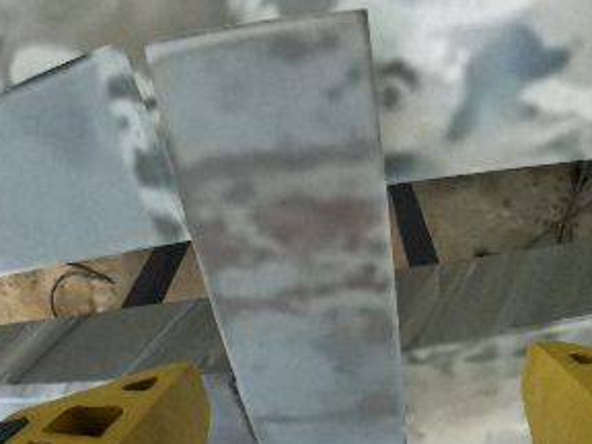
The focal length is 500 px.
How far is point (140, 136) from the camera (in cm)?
8.7
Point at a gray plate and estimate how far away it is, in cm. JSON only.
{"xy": [307, 344], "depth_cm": 11.4}
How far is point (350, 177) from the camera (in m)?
0.094
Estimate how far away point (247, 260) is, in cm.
10.2
